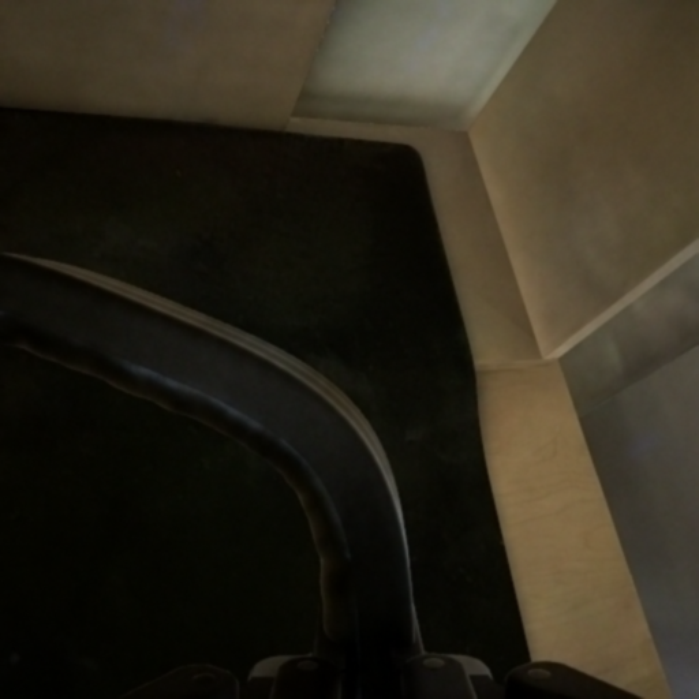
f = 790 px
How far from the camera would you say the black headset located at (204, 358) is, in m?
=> 0.155 m.
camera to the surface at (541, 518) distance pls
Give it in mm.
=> 628 mm.
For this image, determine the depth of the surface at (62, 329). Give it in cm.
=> 15.7 cm.
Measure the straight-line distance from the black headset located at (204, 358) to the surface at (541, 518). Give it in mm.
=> 523 mm.
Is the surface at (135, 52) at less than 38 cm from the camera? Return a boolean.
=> False
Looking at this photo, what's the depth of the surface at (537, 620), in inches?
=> 23.2 in.
